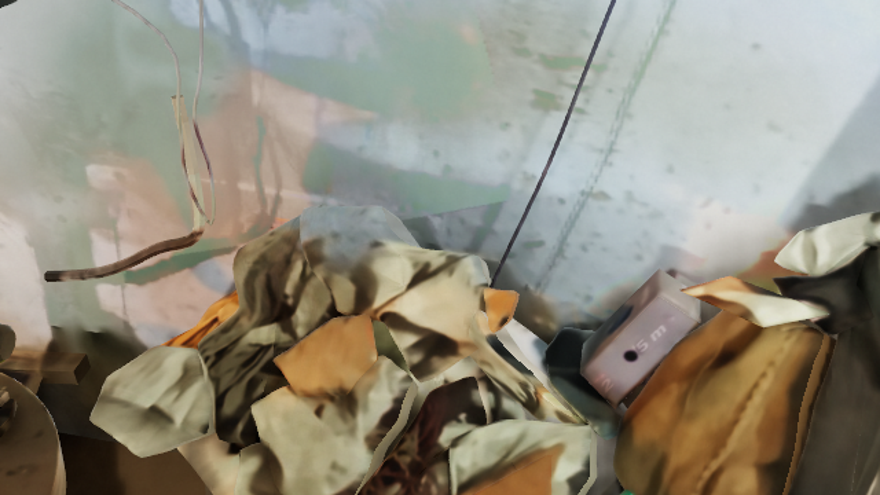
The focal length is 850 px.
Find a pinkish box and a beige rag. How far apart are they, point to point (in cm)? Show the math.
Pinkish box: at (659, 319), depth ≈ 115.1 cm
Beige rag: at (370, 246), depth ≈ 110.6 cm
Offset in the image plane ≈ 39.8 cm
Depth offset = 115.1 − 110.6 = 4.5 cm
Distance = √(offset in the image plane² + depth offset²) = √(39.8² + 4.5²) = 40.1 cm
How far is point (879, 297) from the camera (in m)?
1.00
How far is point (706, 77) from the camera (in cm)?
110.3
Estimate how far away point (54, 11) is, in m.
1.17
